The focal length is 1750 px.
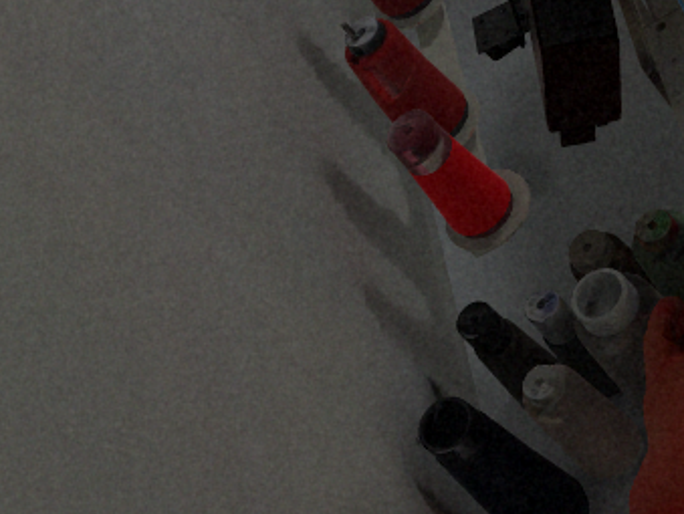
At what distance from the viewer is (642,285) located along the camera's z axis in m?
1.234

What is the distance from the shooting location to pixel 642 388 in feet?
4.145

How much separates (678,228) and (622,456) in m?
0.176

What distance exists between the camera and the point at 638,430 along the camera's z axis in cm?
134.1

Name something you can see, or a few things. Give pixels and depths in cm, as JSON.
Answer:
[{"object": "tall dark cylinder", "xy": [471, 438], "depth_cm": 122.6}, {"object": "bright red thread cone", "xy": [424, 156], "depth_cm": 127.3}]

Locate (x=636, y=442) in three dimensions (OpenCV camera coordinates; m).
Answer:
(0.221, 0.140, 1.331)

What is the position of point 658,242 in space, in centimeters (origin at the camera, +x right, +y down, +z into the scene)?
(22.7, -0.9, 128.1)

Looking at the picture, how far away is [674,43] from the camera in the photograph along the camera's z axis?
1386mm

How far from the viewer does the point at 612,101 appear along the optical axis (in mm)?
1052

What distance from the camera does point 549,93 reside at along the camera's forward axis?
1.037 metres

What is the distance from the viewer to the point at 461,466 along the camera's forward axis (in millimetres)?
1242

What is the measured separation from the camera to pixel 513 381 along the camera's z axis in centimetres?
136.6

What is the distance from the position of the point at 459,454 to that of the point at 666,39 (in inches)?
15.21
